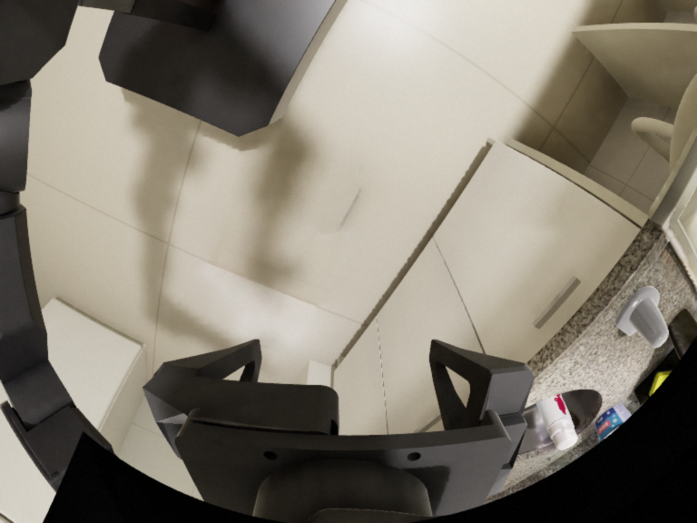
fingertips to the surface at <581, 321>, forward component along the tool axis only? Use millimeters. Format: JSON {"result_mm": 201}
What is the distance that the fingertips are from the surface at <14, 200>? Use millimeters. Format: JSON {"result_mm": 351}
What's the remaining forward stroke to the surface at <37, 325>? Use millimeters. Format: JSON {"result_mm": 56}
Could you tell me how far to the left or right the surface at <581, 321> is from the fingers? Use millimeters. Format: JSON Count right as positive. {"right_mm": 357}
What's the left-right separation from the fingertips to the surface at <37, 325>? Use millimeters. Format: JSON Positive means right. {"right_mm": -353}
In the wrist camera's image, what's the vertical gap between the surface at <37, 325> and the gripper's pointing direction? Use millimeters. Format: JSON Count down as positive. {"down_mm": 40}
